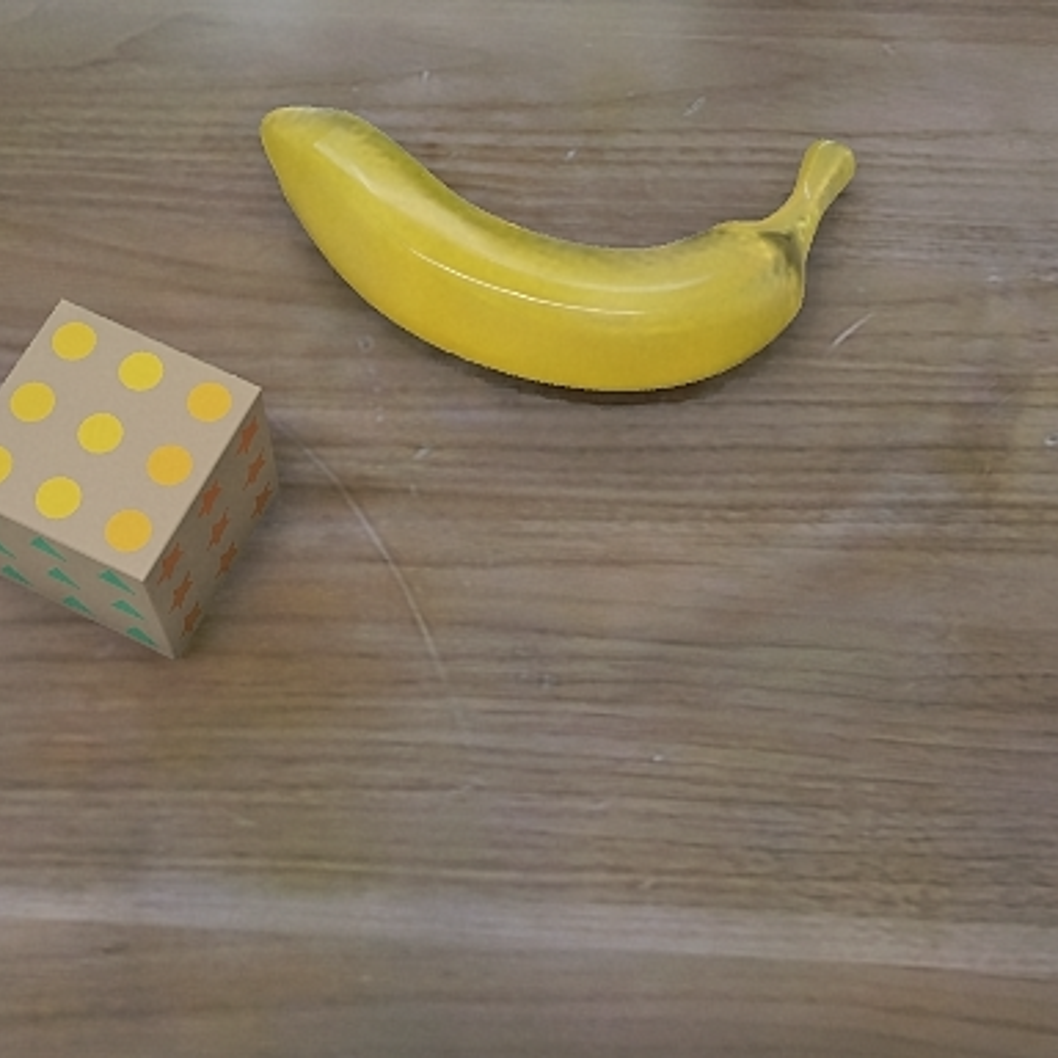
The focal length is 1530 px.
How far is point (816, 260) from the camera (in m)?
0.449
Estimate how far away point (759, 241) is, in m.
0.415
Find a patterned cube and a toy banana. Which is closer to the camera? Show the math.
Patterned cube: pixel (122, 494), depth ≈ 35.2 cm
Toy banana: pixel (574, 329), depth ≈ 40.3 cm
Depths: 35.2 < 40.3
Closer to the camera: patterned cube
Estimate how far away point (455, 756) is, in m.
0.387
